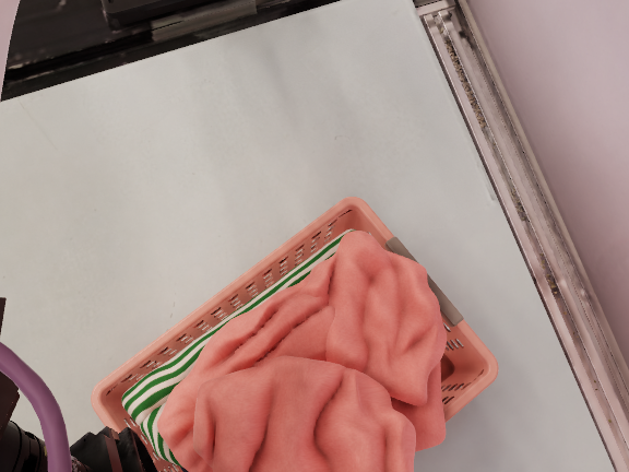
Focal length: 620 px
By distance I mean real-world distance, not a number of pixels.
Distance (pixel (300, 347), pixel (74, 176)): 32.5 centimeters
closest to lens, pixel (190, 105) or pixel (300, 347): pixel (300, 347)
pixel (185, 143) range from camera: 64.6 centimeters
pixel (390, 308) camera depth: 48.2 centimeters
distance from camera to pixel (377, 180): 64.1 centimeters
